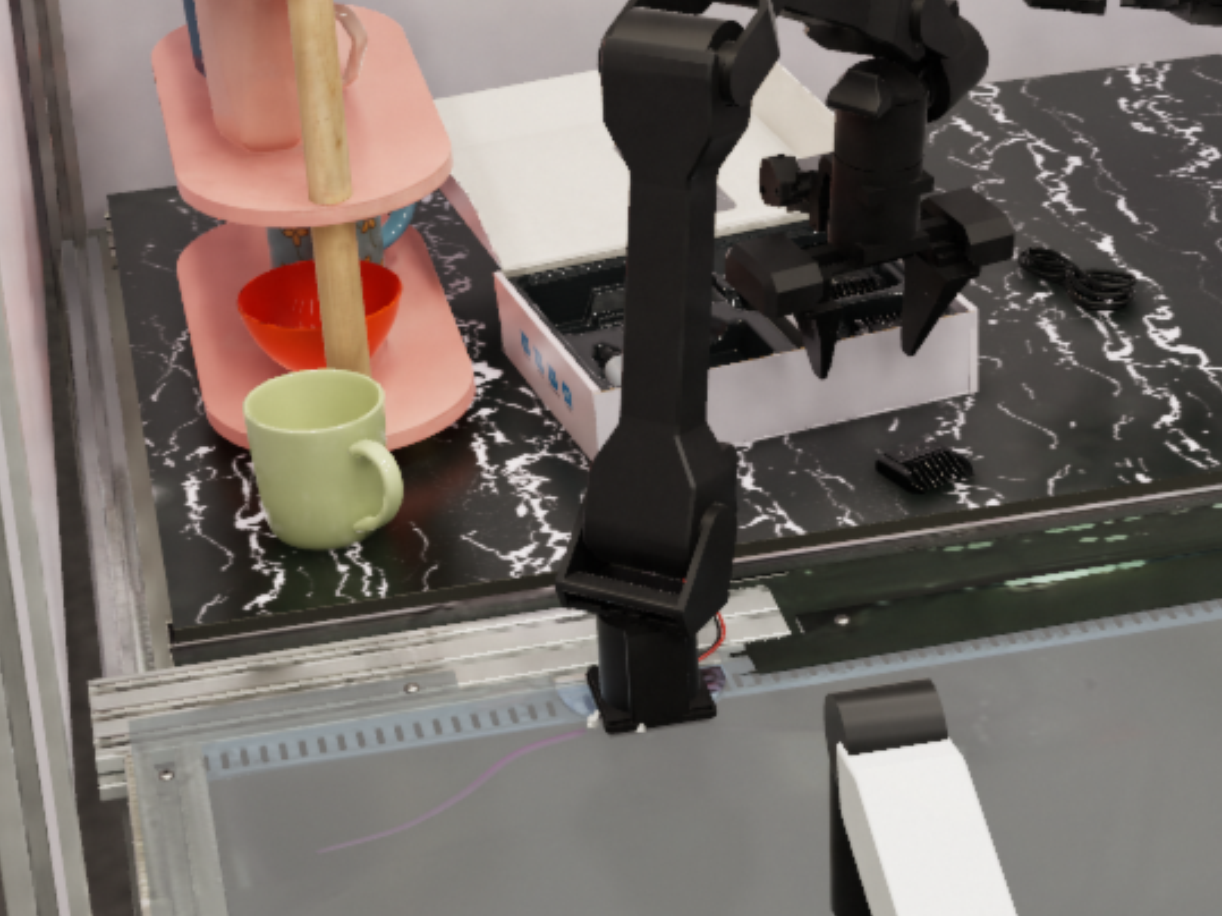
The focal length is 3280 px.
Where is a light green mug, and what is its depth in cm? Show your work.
Position in the image: (286, 420)
Edges: (307, 369), (342, 546)
Size in the image = √((342 - 307)² + (546 - 369)²) = 180 px
True size ≈ 11.8 cm
Distance = focal length × true size / size in the image = 3280 × 11.8 / 180 = 215.0 cm
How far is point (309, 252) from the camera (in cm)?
229.7
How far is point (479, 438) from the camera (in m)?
2.205
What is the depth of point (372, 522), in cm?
204.7
